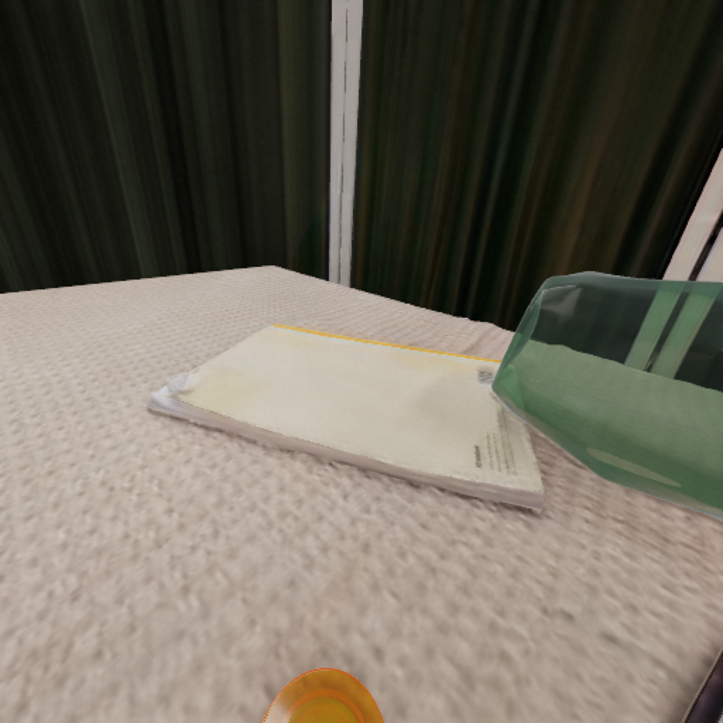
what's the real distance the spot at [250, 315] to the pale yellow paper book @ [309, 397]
Just about 18.8 centimetres.
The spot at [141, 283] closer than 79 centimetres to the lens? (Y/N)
Y.
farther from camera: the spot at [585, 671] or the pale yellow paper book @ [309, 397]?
The pale yellow paper book @ [309, 397], it's more distant.
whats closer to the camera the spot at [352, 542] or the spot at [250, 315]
The spot at [352, 542] is closer to the camera.
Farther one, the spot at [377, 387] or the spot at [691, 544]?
It's the spot at [377, 387].
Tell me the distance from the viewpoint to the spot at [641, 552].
The depth is 12.9 centimetres.
